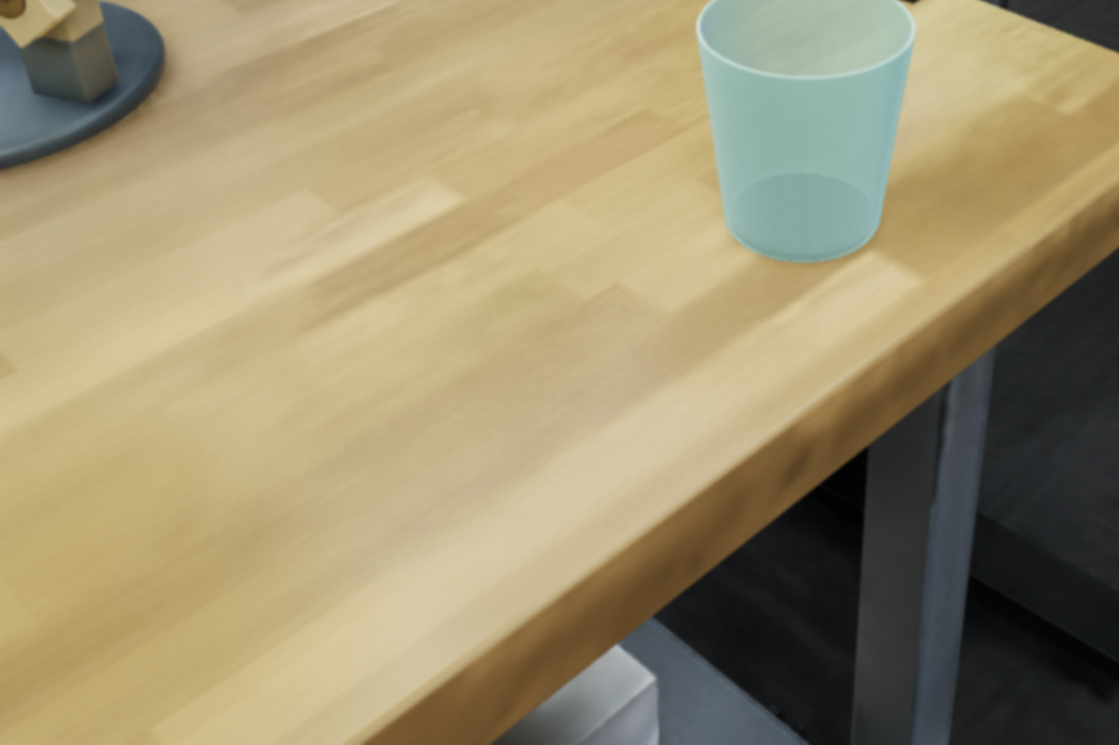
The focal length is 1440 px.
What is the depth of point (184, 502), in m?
0.430
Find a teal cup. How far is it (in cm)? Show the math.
Position in the image: (790, 96)
Endpoints: (709, 118), (899, 118)
Span in the image = 899 - 709 = 190 px
True span ≈ 6.6 cm
Distance = focal length · true span / span in the image = 1440 · 6.6 / 190 = 50.0 cm
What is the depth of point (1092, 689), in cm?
121.8
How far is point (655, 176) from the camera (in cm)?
57.1
